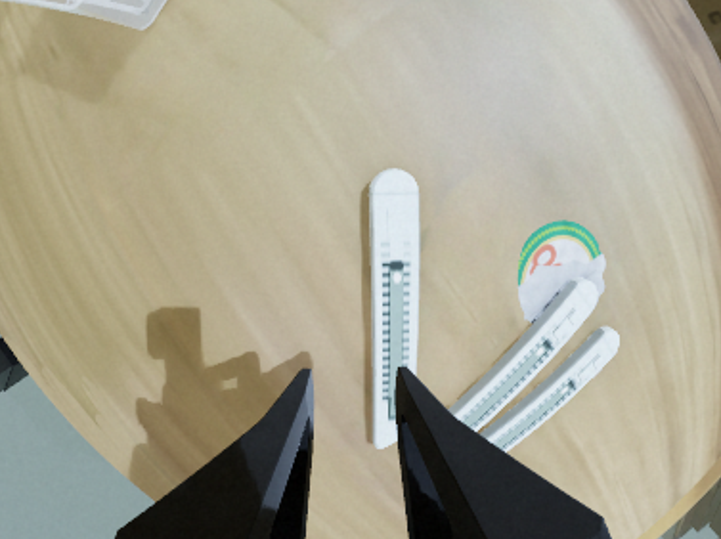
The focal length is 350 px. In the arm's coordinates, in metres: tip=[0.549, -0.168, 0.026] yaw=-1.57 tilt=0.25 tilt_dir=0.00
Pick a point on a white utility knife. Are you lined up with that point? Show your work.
White utility knife: pixel (389, 302)
Spot straight below the gripper: (350, 307)
Gap right in the image ≈ 0.018 m
Gap up in the image ≈ 0.005 m
Image right, in the arm's axes = (cos(yaw), sin(yaw)) = (cos(-1.57), sin(-1.57)) = (0.001, -1.000)
Image up, in the arm's axes = (-sin(yaw), cos(yaw)) = (1.000, 0.001)
Move = gap right × image right + gap up × image up = 0.018 × (0.001, -1.000) + 0.005 × (1.000, 0.001) = (0.005, -0.018) m
Target = tip + move = (0.549, -0.168) + (0.005, -0.018) = (0.554, -0.186) m
Length of the move = √(0.005² + (-0.018)²) = 0.019 m
Lined up (within 0.02 m)? 0.019 < 0.02, so yes
